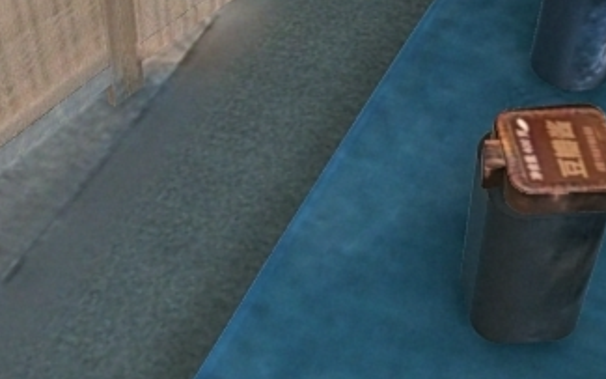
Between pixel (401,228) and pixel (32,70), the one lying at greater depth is pixel (32,70).
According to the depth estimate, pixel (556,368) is 24 inches from the camera.
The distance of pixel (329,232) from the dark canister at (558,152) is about 6 inches.
